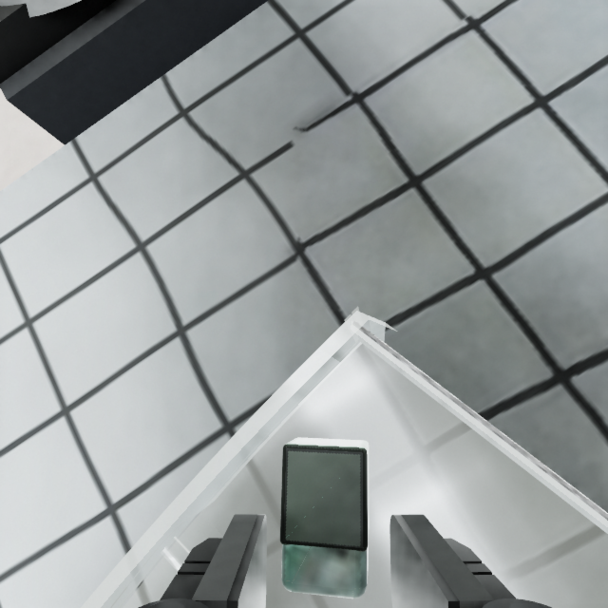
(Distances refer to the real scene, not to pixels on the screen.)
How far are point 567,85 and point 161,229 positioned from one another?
148 mm

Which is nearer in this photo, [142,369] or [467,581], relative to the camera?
[467,581]

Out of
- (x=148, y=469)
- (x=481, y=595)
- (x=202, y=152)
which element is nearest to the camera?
(x=481, y=595)

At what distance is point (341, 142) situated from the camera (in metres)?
0.15

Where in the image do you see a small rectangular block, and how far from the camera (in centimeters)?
(341,536), 9.5 centimeters

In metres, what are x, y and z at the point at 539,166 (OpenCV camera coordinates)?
(0.076, -0.044, 0.138)

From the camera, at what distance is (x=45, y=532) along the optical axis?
0.14 meters

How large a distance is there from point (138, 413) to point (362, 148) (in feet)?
0.39

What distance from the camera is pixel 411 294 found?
5.41 inches

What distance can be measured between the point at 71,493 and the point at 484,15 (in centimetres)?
21.9

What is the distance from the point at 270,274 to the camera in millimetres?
147

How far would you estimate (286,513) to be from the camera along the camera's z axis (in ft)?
0.32

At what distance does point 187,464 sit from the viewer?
139 millimetres

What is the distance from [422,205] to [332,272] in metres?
0.04

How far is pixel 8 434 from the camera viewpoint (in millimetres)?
152

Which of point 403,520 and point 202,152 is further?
point 202,152

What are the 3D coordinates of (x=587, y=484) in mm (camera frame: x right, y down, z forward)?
(79, 50, 119)

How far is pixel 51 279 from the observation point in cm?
16.2
